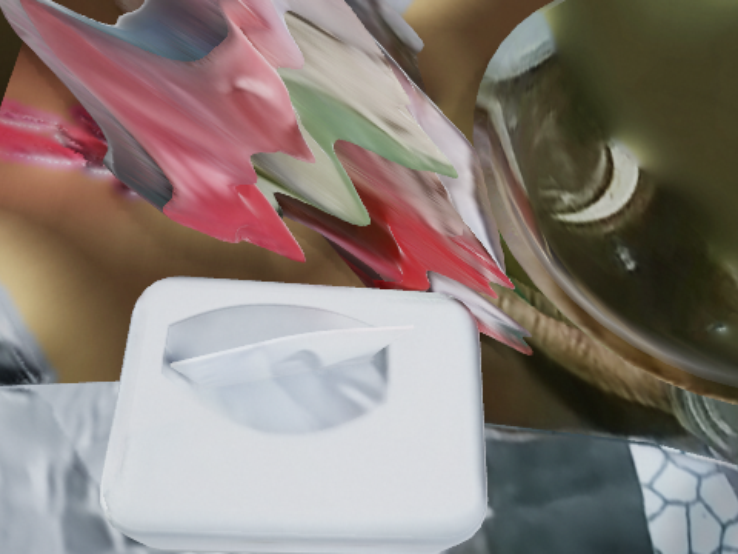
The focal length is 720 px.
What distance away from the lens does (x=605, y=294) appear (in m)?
0.492

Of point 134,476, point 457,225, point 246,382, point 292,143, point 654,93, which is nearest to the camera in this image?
point 134,476

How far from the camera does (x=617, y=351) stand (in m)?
0.416

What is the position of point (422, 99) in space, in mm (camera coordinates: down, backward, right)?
(-121, -487, 36)

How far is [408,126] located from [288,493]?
7.87 inches

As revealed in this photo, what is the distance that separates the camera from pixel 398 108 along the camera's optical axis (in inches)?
15.73

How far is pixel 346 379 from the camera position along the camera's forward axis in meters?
0.359

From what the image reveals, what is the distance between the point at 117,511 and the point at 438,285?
0.795 ft

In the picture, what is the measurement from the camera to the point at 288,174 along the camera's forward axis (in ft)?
1.446

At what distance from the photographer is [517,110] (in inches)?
20.13

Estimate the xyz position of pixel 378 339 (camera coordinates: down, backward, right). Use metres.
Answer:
(0.029, -0.336, 0.005)

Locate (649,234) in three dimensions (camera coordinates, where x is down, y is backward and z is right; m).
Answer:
(-0.031, -0.518, 0.205)

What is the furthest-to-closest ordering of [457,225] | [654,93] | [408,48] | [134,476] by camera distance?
[654,93], [408,48], [457,225], [134,476]

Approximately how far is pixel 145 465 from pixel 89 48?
0.937 feet

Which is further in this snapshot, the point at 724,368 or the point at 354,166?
the point at 354,166

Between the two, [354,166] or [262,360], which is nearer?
[262,360]

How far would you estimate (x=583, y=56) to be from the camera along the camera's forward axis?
55.4 cm

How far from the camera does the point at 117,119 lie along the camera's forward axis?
1.374ft

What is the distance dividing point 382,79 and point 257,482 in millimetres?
225

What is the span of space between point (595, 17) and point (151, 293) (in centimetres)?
39.7

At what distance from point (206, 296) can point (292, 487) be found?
0.106 metres

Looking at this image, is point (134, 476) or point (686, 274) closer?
point (134, 476)

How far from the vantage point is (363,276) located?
1.506 ft
